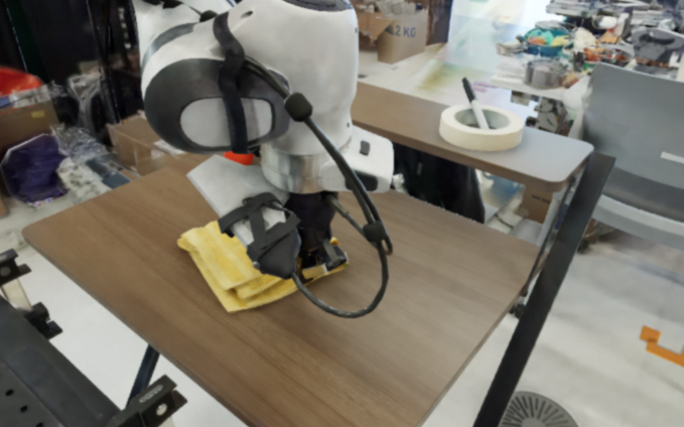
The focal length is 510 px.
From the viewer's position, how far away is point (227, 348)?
558 millimetres

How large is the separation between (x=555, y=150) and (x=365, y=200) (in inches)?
16.66

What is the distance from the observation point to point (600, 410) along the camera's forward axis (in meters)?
1.309

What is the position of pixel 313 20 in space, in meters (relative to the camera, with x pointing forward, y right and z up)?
(0.370, -0.020, 0.140)

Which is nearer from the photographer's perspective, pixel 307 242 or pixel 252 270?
pixel 307 242

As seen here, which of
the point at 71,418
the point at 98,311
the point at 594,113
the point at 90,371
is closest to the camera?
the point at 71,418

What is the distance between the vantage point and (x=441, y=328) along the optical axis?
22.99 inches

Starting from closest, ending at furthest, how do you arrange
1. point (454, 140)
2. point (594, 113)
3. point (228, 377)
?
1. point (228, 377)
2. point (454, 140)
3. point (594, 113)

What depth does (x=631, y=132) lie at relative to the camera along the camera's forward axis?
1.181 metres

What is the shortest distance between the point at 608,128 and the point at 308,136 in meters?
1.043

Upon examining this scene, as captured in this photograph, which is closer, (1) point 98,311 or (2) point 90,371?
(2) point 90,371

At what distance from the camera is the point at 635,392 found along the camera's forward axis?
1.357 m

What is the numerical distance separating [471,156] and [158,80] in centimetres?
42.5

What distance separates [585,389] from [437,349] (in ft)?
3.382

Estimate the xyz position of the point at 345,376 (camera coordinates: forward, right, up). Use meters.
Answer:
(0.528, 0.003, -0.170)

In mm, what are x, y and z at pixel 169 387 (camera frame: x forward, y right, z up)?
(384, -131, -132)

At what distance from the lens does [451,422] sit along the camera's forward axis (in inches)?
50.21

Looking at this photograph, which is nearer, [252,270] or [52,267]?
[252,270]

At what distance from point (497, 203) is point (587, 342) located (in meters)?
0.775

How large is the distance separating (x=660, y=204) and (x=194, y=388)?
50.83 inches

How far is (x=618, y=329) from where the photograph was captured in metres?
1.547

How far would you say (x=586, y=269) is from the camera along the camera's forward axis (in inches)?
70.40

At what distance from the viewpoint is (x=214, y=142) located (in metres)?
0.398
